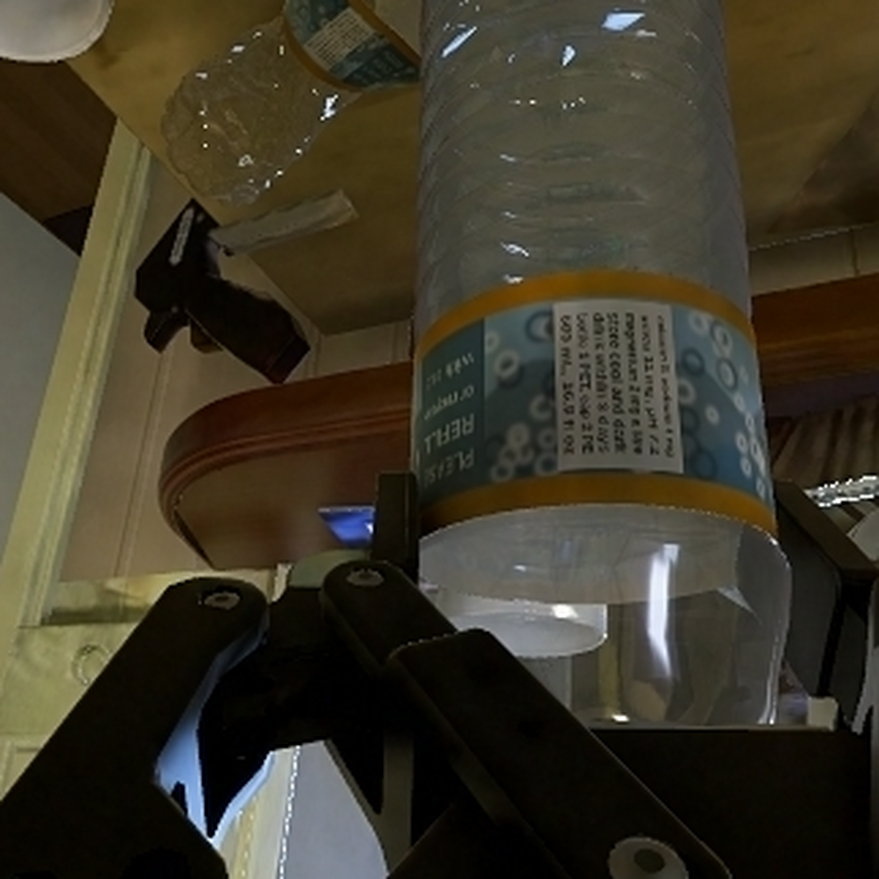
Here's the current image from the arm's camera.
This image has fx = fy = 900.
Operator: By how much should the gripper move forward to bring its tips level with the clear bottle at (366, 4)?
A: 39.8 cm
B: 26.8 cm
Robot: B
Operator: Tell me the up/down offset of the clear bottle at (366, 4) relative to the end effector's line of sight in the wrist image.
A: up by 10.2 cm
B: down by 10.2 cm
Robot: A
Operator: Looking at the gripper, is the clear bottle at (366, 4) off to its left or its right?
A: right
B: left
Robot: B
